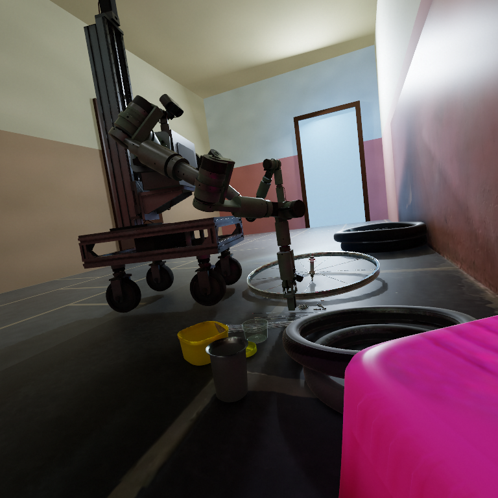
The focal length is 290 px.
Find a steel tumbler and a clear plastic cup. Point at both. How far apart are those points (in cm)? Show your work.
Steel tumbler: pixel (230, 386), depth ≈ 57.0 cm
Clear plastic cup: pixel (252, 329), depth ≈ 82.0 cm
Offset in the image plane ≈ 6.2 cm
Depth offset = 82.0 - 57.0 = 25.0 cm
Straight-line distance = sqrt(offset in the image plane^2 + depth offset^2) = sqrt(6.2^2 + 25.0^2) = 25.8 cm
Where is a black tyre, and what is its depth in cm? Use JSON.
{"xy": [412, 227], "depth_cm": 194.4}
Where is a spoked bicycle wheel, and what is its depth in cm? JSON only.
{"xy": [340, 292], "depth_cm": 115.2}
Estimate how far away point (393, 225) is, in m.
2.381
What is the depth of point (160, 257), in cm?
113.8
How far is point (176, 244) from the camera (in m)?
1.379
